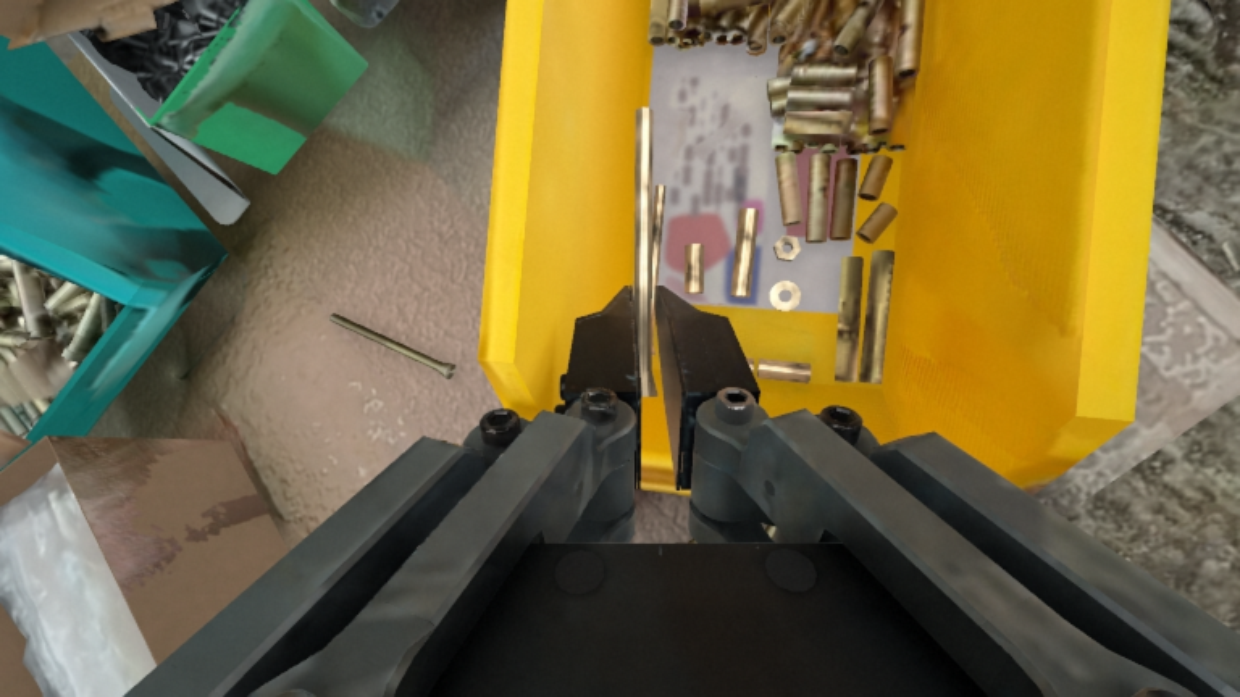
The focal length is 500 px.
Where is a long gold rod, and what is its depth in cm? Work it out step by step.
Position in the image: (645, 254)
Edges: (642, 108), (647, 396)
Size in the image = √((647 − 642)² + (396 − 108)²) = 288 px
Physical size ≈ 7.6 cm
Depth = focal length × physical size / size in the image = 500 × 7.6 / 288 = 13.2 cm
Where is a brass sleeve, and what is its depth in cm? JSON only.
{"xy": [908, 12], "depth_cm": 19.1}
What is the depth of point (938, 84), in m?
0.179
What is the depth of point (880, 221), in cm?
20.3
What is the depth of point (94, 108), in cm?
29.7
